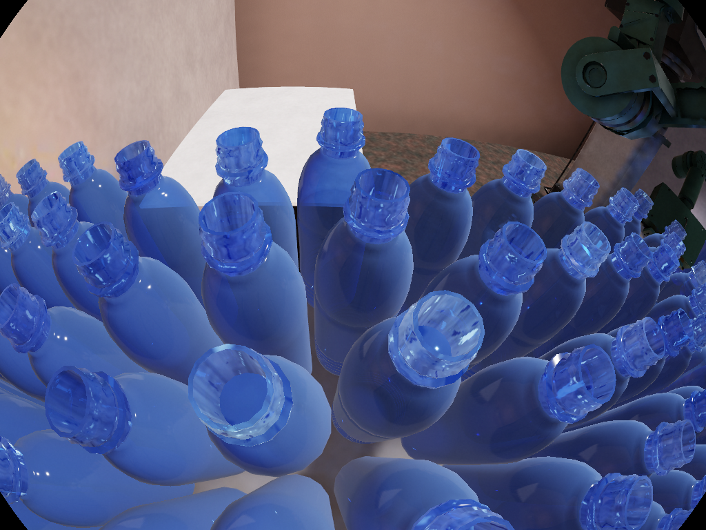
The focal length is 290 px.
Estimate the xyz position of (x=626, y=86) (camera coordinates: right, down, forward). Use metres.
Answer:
(0.172, -0.112, 0.097)

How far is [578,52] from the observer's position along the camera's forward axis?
0.396 feet

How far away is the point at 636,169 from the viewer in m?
0.371

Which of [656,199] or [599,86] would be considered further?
[656,199]

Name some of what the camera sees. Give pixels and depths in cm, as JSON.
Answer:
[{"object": "open bottle", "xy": [282, 435], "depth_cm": 8.4}]

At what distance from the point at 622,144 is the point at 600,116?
0.452 metres

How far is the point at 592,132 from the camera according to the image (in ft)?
1.389

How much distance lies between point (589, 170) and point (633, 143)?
0.130 m

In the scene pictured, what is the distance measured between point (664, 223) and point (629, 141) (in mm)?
173

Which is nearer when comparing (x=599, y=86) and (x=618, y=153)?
(x=599, y=86)

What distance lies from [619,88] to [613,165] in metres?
0.471

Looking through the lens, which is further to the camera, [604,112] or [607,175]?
[607,175]

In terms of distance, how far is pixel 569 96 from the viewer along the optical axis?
144mm

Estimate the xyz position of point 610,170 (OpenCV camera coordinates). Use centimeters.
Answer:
(52.8, -19.4, 40.3)

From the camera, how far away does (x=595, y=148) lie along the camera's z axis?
0.427 meters

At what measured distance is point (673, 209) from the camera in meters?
0.287

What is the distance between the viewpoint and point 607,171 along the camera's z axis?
16.18 inches

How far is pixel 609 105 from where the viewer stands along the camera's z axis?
4.62 inches
